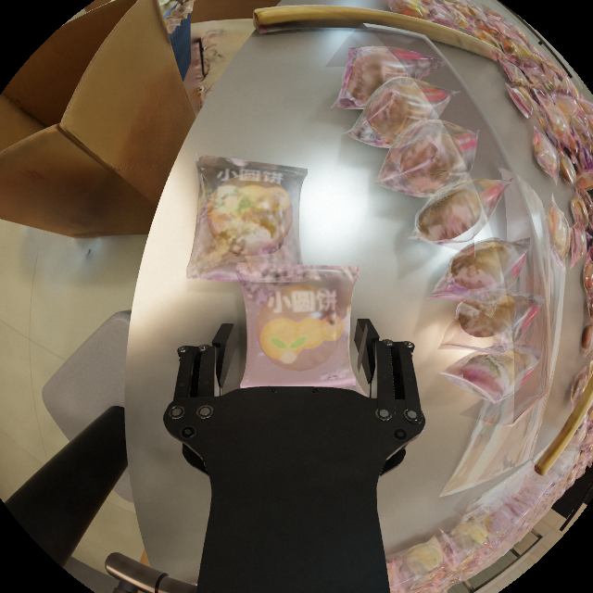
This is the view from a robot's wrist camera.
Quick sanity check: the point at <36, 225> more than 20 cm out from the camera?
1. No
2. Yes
2

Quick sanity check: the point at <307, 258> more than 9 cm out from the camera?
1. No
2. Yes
2

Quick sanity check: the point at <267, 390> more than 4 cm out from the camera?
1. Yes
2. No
1

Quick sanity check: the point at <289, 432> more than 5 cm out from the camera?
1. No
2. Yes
2

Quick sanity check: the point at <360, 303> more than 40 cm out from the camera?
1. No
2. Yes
1

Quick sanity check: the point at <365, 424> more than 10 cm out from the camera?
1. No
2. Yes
1

